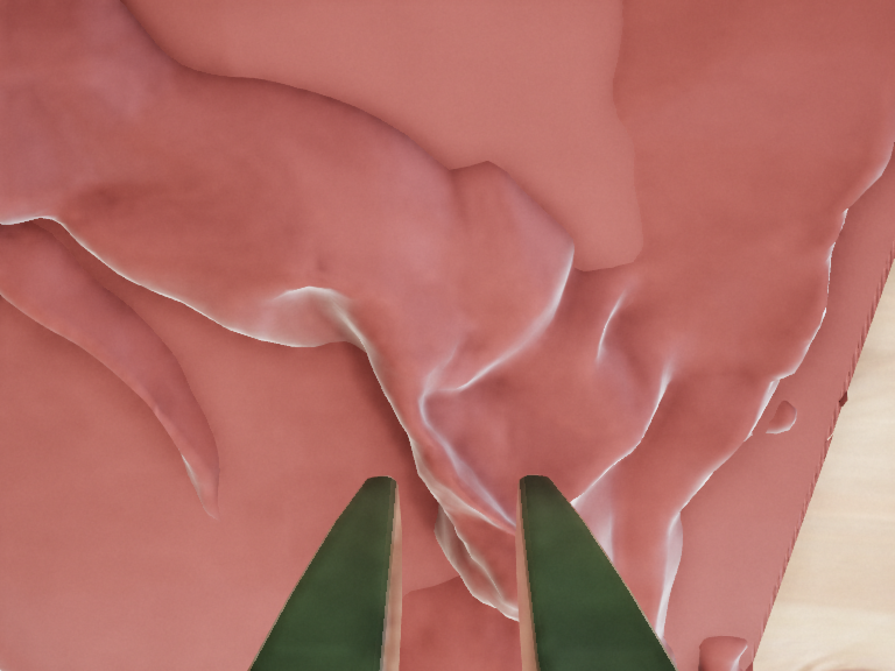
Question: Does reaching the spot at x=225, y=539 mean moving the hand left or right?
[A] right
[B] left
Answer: B

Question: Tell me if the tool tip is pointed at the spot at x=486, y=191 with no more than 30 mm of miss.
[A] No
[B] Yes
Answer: B

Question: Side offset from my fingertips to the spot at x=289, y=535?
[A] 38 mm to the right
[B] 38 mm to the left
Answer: B

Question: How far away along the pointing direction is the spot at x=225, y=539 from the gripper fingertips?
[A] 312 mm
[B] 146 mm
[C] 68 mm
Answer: C

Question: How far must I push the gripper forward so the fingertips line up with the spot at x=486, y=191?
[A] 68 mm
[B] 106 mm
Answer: A

